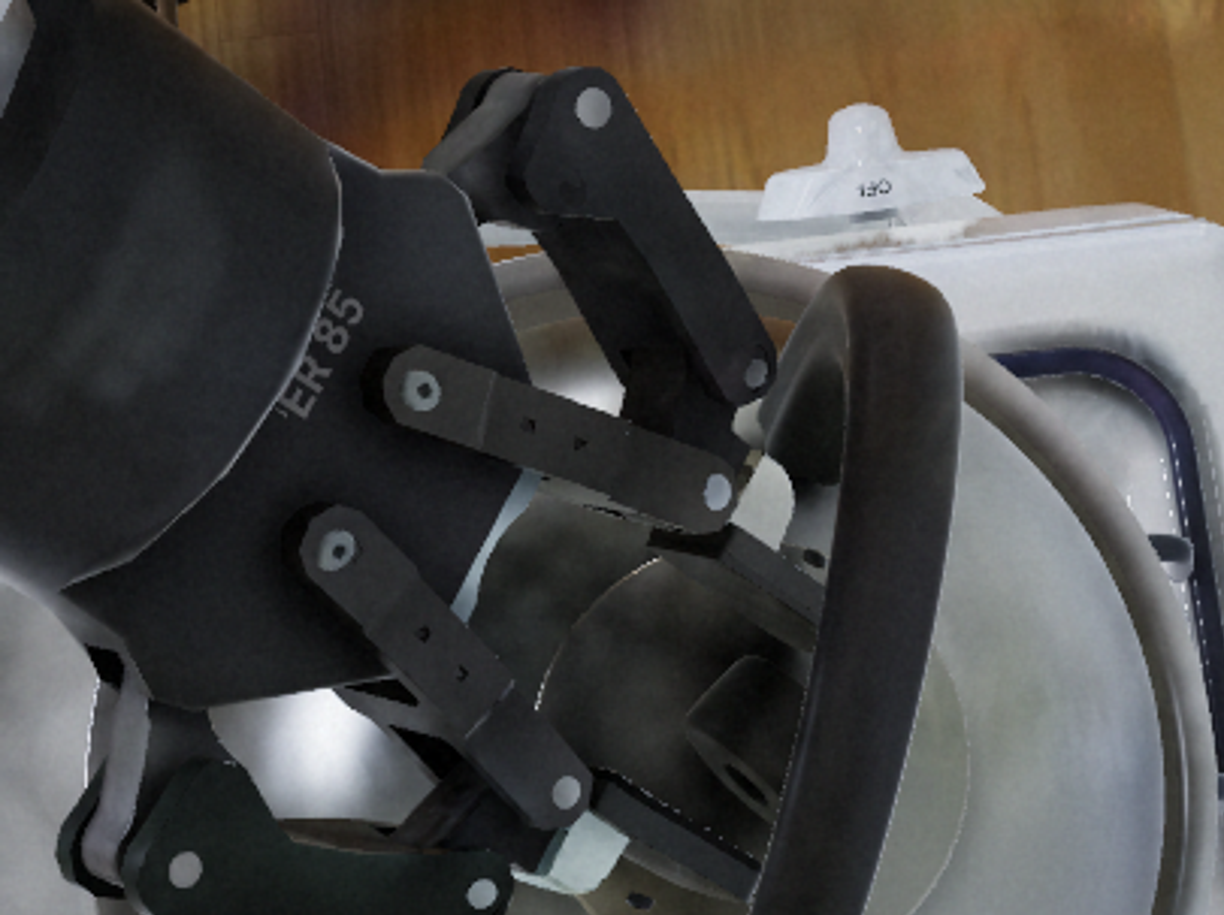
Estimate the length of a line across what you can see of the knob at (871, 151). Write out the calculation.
Actual size ≈ 3.0 cm
Edge pixels: (871, 106), (871, 220)
Apparent size = 220 − 106 = 114 px
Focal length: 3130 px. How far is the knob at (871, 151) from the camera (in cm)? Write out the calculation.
Distance from the camera = focal length × actual size ÷ apparent size = 3130 × 3.0 ÷ 114 = 82.4 cm
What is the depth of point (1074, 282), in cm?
77.1
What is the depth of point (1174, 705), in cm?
61.9
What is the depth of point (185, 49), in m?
0.404
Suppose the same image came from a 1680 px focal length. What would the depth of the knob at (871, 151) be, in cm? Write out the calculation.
Distance from the camera = focal length × actual size ÷ apparent size = 1680 × 3.0 ÷ 114 = 44.2 cm
